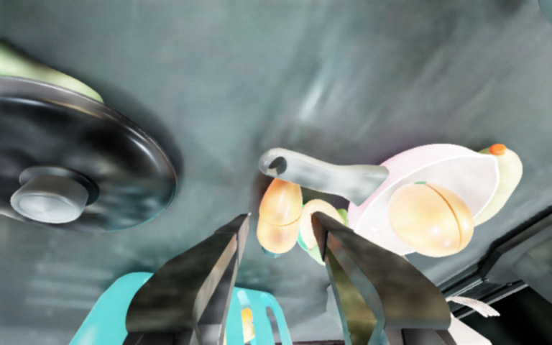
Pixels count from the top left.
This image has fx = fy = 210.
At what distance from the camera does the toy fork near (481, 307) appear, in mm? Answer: Approximately 170 mm.
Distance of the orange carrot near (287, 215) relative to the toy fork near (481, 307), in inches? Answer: About 7.2 in, straight-line.
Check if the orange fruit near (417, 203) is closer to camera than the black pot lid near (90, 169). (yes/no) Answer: No
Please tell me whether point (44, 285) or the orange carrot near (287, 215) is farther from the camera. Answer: Point (44, 285), by depth.
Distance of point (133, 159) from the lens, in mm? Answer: The camera is 114 mm from point (133, 159).
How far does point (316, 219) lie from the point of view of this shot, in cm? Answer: It's about 12.5 cm away.
